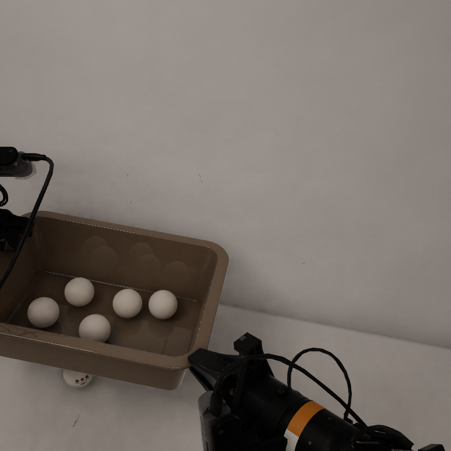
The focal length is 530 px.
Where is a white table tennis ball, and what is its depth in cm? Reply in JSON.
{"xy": [78, 290], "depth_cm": 72.4}
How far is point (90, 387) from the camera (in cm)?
72.8
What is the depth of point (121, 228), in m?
0.758
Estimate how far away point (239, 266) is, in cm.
83.4
